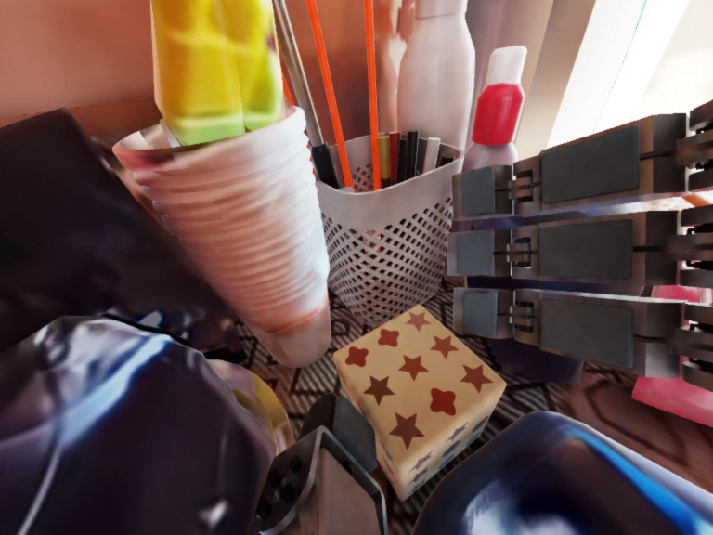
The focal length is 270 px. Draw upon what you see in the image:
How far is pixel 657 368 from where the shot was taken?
0.094 m

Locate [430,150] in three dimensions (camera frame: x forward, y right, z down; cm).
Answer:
(18.0, 4.9, -7.8)

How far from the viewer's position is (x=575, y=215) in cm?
17.8

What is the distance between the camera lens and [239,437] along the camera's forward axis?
0.099 metres

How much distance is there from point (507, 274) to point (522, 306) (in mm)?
18

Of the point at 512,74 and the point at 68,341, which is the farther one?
the point at 512,74

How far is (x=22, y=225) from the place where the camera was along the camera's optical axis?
8.5 cm

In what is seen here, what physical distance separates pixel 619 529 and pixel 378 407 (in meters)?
0.078

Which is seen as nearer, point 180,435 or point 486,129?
point 180,435

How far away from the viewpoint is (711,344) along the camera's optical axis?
8.5 cm

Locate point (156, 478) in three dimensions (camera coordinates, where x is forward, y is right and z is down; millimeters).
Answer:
(85, -63, 67)

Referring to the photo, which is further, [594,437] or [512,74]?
[512,74]

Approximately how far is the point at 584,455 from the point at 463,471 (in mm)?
45

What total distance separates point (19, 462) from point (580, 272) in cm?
20.6

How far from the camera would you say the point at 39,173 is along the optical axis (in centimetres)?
8.9

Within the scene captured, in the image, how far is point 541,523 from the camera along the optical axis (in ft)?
0.279

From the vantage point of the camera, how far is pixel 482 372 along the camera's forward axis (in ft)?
0.383
